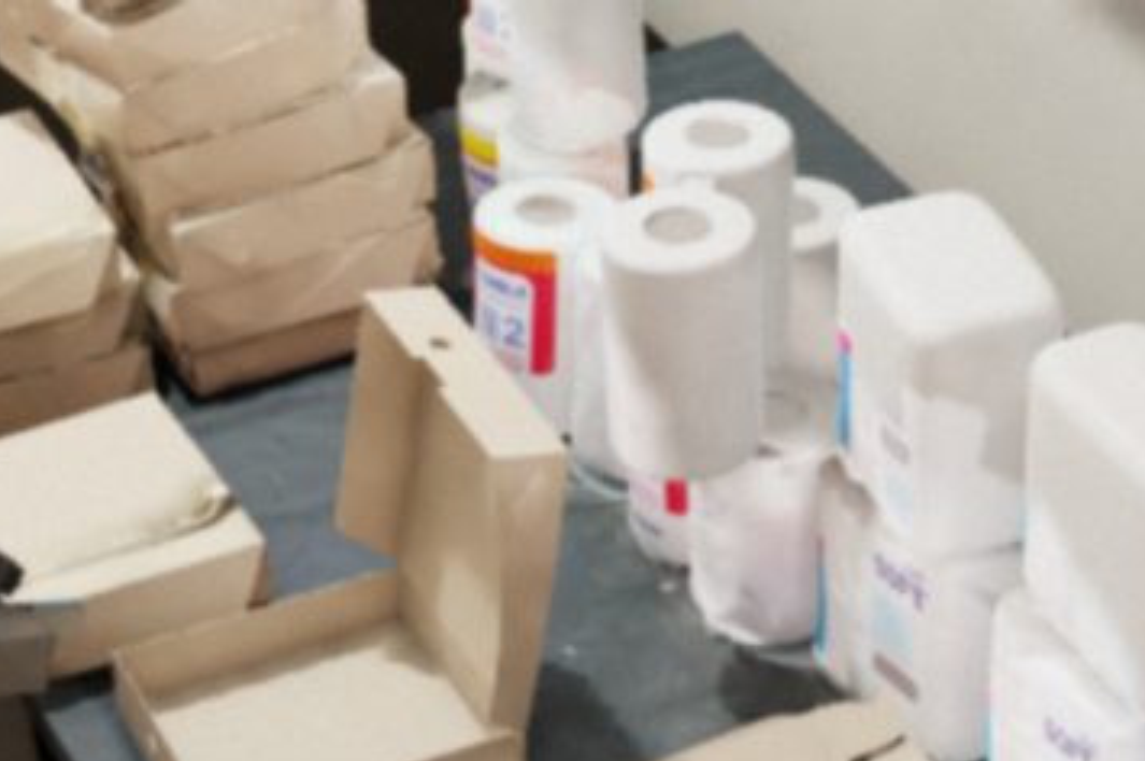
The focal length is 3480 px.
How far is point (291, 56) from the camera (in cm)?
293.8
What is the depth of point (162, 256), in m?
2.99
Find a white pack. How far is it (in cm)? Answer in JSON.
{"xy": [953, 417], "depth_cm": 234.6}
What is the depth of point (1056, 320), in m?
2.33
